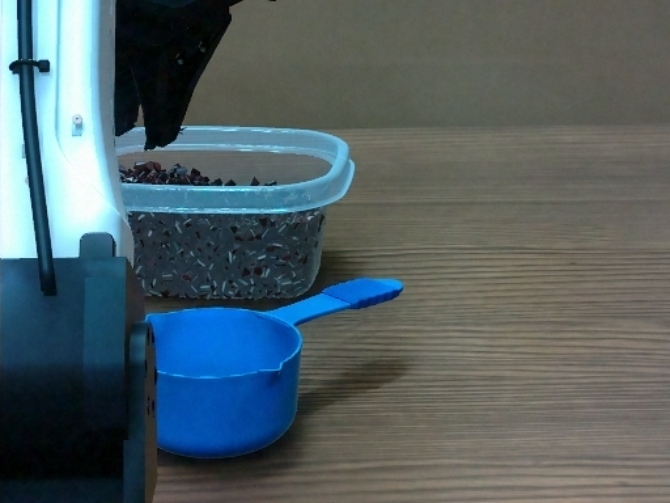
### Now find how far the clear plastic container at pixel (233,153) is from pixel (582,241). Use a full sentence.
Taking depth into account, pixel (582,241) and the clear plastic container at pixel (233,153) are 0.222 metres apart.

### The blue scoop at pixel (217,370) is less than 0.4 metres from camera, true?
No.

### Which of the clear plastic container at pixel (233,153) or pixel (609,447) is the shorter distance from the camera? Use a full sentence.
Of the two, the clear plastic container at pixel (233,153) and pixel (609,447), the one nearest the camera is pixel (609,447).

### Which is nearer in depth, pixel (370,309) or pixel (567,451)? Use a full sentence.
The nearer to the camera, of pixel (370,309) and pixel (567,451), is pixel (567,451).

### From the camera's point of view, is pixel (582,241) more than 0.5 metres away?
Yes.

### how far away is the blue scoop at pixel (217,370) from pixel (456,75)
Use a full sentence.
The estimated distance from the blue scoop at pixel (217,370) to pixel (456,75) is 0.495 metres.

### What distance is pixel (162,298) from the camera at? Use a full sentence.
Pixel (162,298) lies at roughly 1.093 metres from the camera.

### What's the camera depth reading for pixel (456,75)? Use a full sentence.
The z-distance from the camera to pixel (456,75) is 1.389 metres.

